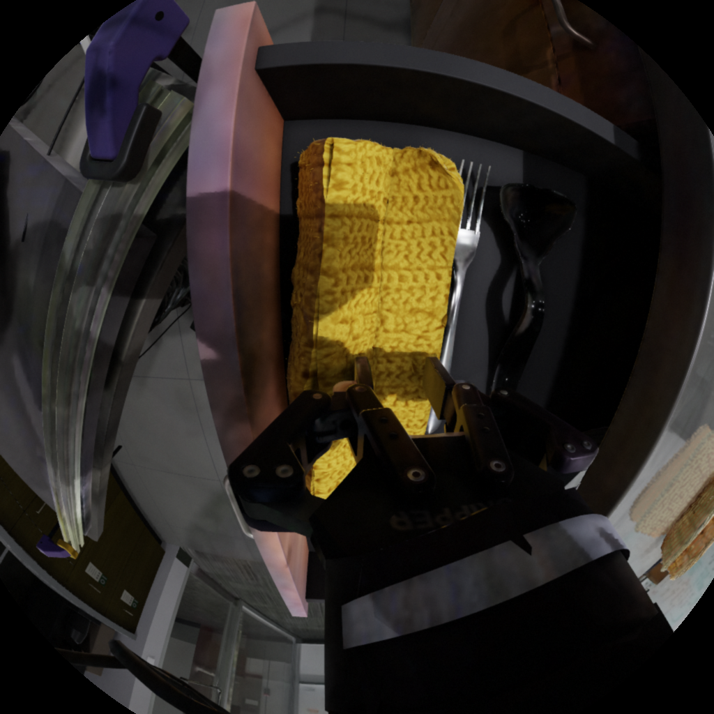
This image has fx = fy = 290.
The depth of the black utensil located at <530, 211> is 16.0 centimeters.
The depth of the silver fork located at <466, 247> is 17.3 centimeters.
The depth of the spot at <231, 139> is 7.7 centimeters.
The depth of the spot at <577, 546> is 2.9 centimeters.
The depth of the spot at <537, 138> is 11.9 centimeters.
